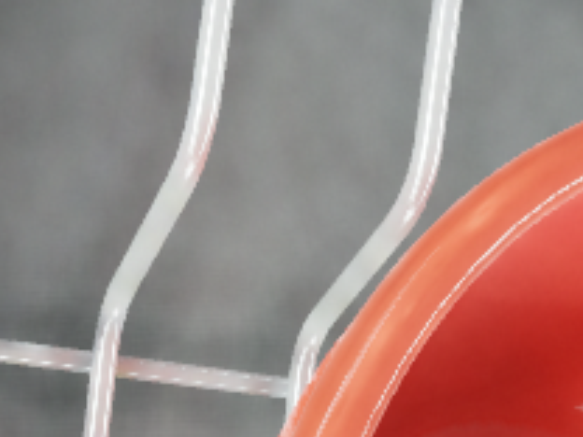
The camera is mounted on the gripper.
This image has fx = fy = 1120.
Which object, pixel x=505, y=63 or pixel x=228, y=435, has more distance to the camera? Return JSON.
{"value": "pixel x=505, y=63"}
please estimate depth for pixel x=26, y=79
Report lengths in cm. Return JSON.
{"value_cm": 17.2}
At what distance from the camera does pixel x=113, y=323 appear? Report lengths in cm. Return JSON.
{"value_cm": 15.3}
